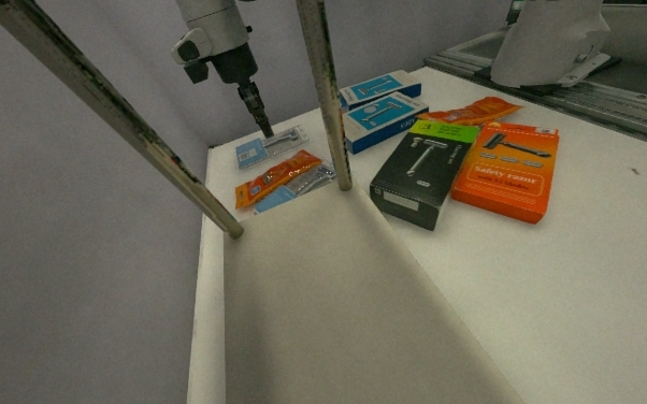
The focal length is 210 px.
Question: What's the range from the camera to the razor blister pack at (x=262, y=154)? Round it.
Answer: It's about 49 cm away.

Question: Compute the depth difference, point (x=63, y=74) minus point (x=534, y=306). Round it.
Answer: I'd say -9 cm.

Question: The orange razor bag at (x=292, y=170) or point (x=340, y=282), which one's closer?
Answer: The closer one is point (x=340, y=282).

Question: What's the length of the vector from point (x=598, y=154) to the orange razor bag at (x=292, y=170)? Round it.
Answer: Estimated: 49 cm.

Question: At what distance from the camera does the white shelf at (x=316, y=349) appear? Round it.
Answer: Its depth is about 17 cm.

